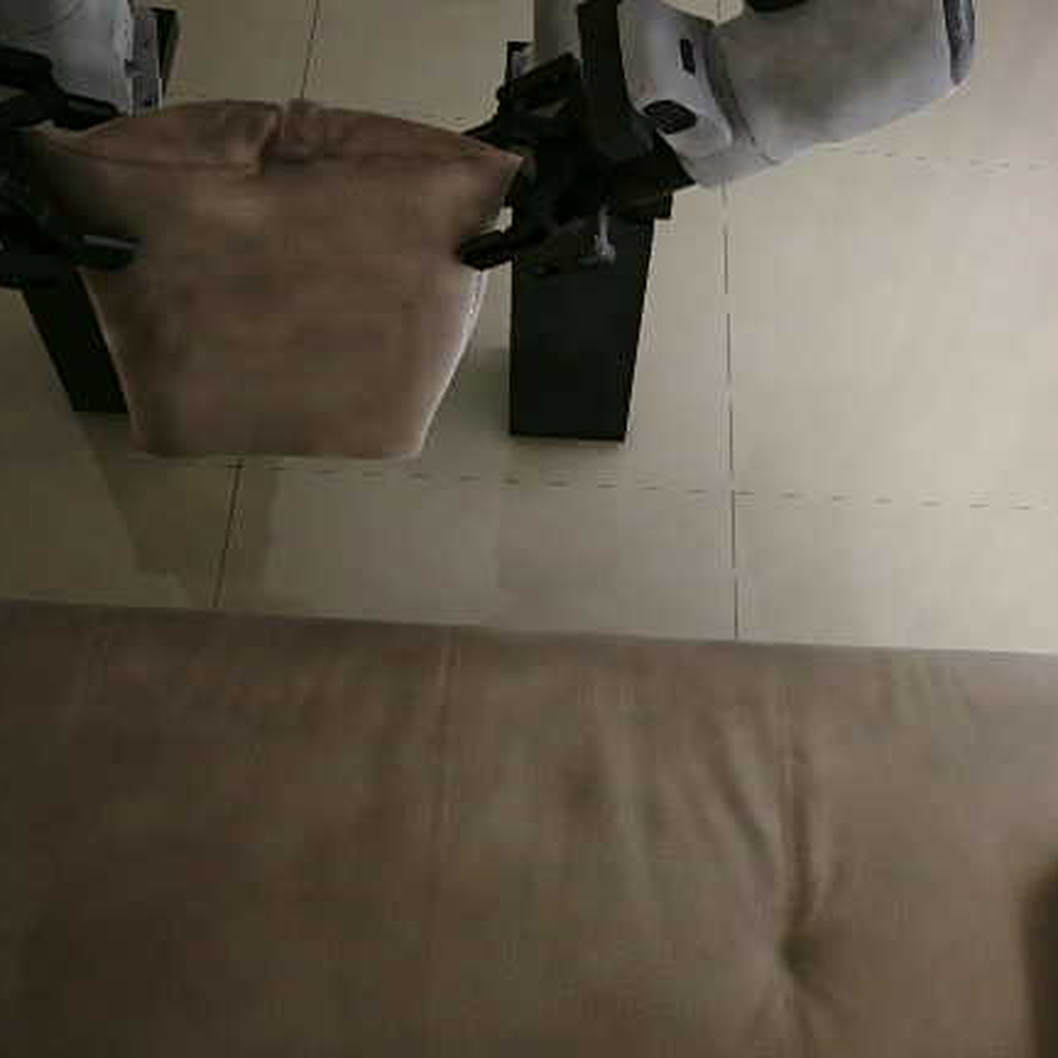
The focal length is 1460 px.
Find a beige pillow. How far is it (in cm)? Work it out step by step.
Pixel: (241, 211)
Endpoints: (83, 279), (487, 279)
Span in pixels = 487 - 83 = 404 px
Real span: about 24.9 cm
Depth = focal length * real span / span in pixels = 1460 * 24.9 / 404 = 90.0 cm
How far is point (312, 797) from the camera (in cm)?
111.6
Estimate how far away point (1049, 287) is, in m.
2.007
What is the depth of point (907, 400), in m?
1.878
